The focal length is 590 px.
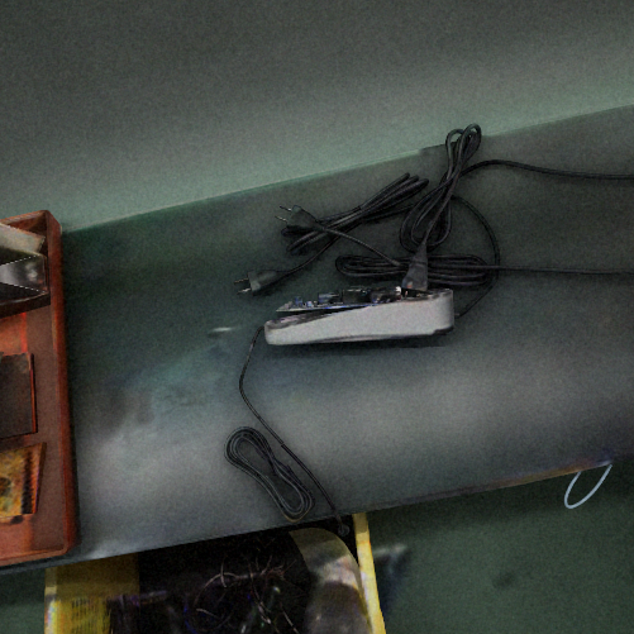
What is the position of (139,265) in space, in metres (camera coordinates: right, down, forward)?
(-0.209, -0.061, 0.679)

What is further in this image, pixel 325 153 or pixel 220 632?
pixel 220 632

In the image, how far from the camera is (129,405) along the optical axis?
0.637 meters

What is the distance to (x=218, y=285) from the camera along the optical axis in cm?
66.5

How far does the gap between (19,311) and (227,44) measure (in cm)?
43.7

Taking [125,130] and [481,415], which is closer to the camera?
[481,415]

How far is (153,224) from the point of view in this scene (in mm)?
691

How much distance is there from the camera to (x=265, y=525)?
1.956 ft

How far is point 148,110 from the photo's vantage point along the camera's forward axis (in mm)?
751

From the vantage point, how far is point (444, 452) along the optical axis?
23.68 inches

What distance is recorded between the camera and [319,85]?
740 mm

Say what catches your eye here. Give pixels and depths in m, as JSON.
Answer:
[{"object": "yellow square slab", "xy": [6, 473], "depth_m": 0.614}, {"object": "bundled black cable", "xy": [451, 179], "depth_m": 0.636}]

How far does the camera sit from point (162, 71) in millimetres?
765

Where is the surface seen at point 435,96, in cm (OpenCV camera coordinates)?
(14.6, -27.2, 72.2)

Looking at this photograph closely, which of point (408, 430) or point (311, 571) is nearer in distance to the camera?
point (408, 430)

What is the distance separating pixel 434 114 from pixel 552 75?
0.149 meters

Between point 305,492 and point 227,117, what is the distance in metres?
0.469

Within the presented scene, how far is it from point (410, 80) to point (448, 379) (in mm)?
378
